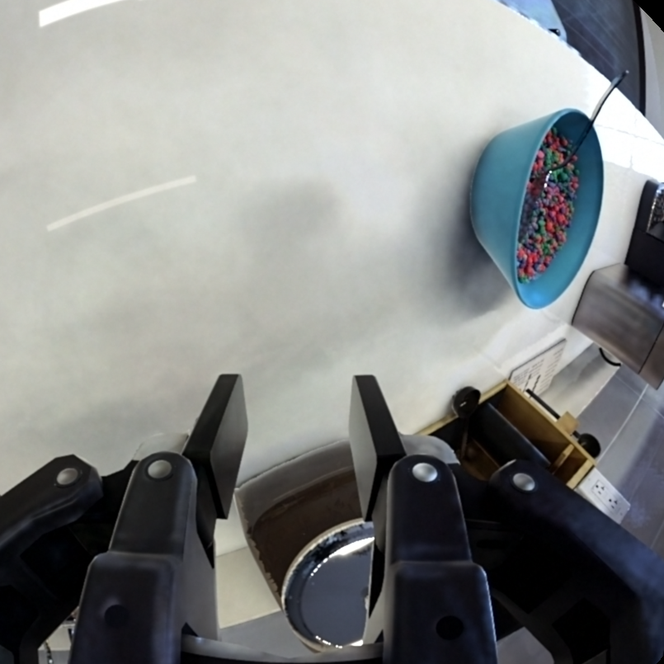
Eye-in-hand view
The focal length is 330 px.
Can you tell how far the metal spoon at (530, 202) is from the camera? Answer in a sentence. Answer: In this image, the depth of the metal spoon at (530, 202) is roughly 21 centimeters.
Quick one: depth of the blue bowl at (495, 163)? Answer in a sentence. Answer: The camera is separated from the blue bowl at (495, 163) by 20 centimeters.
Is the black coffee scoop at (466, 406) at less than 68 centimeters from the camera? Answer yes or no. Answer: yes
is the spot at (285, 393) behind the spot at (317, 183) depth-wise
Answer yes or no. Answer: yes
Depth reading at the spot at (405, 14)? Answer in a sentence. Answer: The spot at (405, 14) has a depth from the camera of 14 centimeters.
